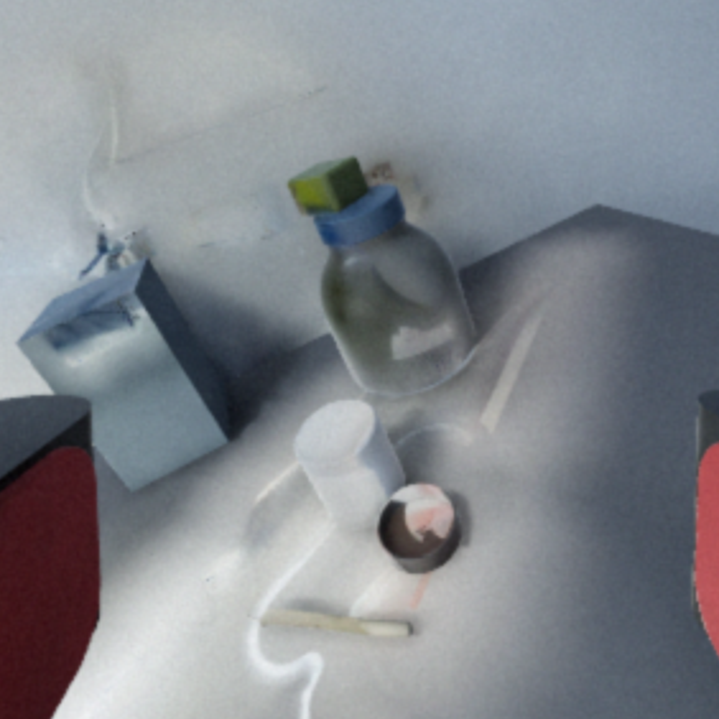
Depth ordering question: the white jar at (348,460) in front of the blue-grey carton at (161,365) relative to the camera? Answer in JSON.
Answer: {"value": true}
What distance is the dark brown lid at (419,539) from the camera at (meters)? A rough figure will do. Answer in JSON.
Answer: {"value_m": 0.38}
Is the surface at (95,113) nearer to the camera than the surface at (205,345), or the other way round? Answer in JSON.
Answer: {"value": "surface at (95,113)"}
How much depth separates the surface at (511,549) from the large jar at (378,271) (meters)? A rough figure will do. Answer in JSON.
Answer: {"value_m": 0.09}
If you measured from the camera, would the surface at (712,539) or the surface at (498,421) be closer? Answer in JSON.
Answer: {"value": "surface at (712,539)"}
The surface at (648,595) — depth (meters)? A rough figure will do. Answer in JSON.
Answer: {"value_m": 0.30}
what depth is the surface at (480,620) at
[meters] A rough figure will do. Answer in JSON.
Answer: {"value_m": 0.33}
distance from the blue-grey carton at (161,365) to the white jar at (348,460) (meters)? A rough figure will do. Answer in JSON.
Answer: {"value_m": 0.23}
